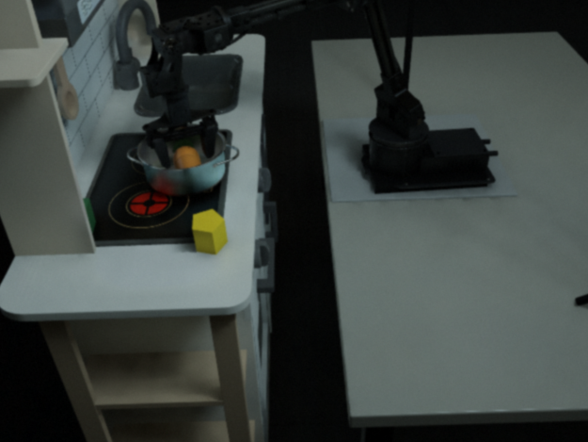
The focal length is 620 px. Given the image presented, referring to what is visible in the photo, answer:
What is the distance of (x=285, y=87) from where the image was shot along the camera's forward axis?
7.706 feet

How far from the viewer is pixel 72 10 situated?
2.061 feet

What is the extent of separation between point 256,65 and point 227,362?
635mm

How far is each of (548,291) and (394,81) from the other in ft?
1.270

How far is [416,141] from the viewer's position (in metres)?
1.010

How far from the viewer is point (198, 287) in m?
0.710

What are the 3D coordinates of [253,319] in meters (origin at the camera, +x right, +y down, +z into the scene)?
(-0.057, 0.137, 0.866)

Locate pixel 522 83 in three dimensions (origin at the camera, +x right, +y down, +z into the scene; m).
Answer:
(0.507, -0.305, 1.364)

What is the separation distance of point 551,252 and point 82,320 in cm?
68.3

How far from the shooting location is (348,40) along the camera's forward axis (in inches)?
62.33

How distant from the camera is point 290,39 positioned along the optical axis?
2.722 metres

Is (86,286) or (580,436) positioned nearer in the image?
(86,286)

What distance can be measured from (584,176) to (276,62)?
1.667 m

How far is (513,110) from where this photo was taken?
1.268m

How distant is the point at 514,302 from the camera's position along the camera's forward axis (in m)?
0.848

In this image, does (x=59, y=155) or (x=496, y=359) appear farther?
(x=496, y=359)

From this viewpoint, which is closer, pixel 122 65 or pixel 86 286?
pixel 86 286

